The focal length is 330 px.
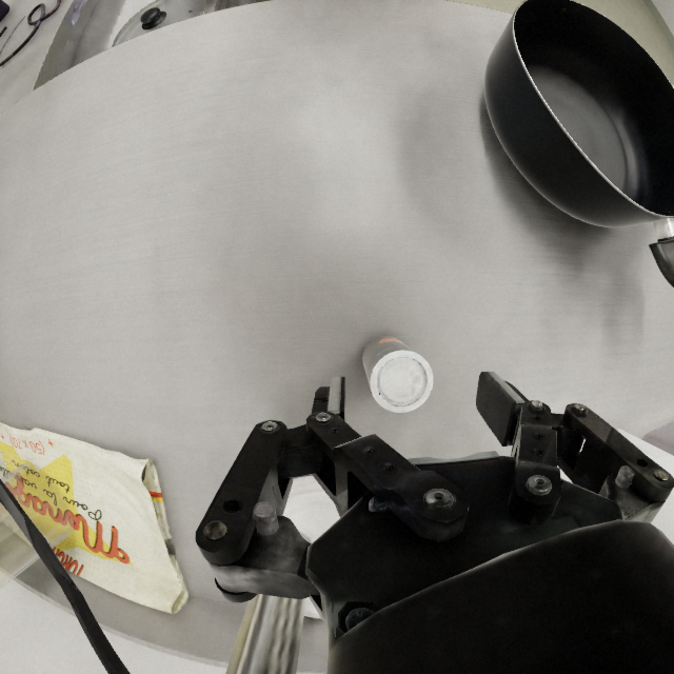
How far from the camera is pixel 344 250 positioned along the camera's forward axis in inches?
11.18

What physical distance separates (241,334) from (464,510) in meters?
0.263

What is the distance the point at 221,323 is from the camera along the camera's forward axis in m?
0.294

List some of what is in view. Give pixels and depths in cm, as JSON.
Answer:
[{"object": "printed towel", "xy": [108, 520], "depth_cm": 32.0}]

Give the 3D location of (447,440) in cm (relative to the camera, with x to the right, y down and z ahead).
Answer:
(10.7, 10.1, 30.0)

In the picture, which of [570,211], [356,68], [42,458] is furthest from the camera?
[42,458]

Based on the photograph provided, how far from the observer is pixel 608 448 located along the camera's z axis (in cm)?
8.0

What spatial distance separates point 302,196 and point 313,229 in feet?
0.107

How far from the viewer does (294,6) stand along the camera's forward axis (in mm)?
253

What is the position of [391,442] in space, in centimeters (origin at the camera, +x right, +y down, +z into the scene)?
(5.1, 10.0, 30.1)

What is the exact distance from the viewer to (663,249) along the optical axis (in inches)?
6.83

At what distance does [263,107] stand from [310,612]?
1.854ft

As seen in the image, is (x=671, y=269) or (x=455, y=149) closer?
(x=671, y=269)

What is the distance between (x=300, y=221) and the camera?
0.282 meters

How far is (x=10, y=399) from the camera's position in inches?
12.37

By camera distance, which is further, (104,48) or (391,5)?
(104,48)

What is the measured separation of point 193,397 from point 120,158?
278 mm

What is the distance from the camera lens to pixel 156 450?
1.017ft
